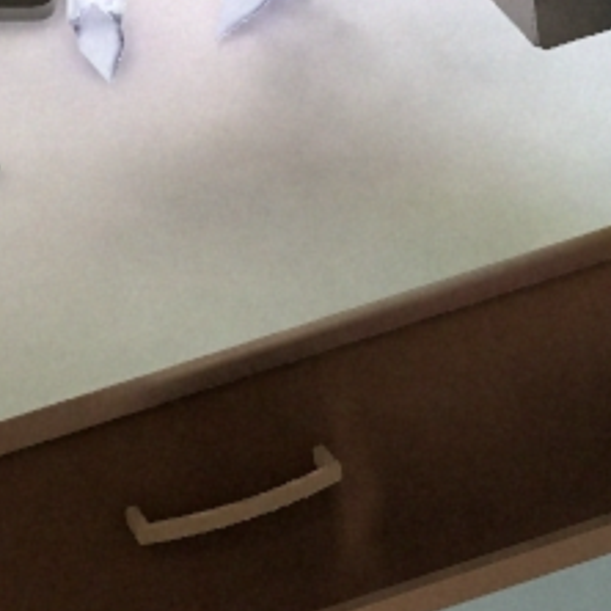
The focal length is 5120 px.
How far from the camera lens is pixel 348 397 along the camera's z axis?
226.3 centimetres

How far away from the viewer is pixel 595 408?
231.7 centimetres

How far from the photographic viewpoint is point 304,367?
7.371 feet

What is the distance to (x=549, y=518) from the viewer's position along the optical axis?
233.7cm

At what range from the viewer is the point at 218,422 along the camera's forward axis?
7.363ft

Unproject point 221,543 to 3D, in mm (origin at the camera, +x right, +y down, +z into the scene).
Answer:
(-37, 106, 2276)

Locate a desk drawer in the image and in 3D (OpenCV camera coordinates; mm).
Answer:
[122, 507], at (-80, 89, 2247)

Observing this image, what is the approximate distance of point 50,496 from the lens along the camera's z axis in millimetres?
2231

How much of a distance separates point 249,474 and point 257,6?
0.286 meters

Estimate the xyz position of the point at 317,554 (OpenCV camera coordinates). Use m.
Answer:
(0.006, 0.112, 2.299)

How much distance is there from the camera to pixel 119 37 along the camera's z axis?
244.1cm

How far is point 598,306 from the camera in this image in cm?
228.9
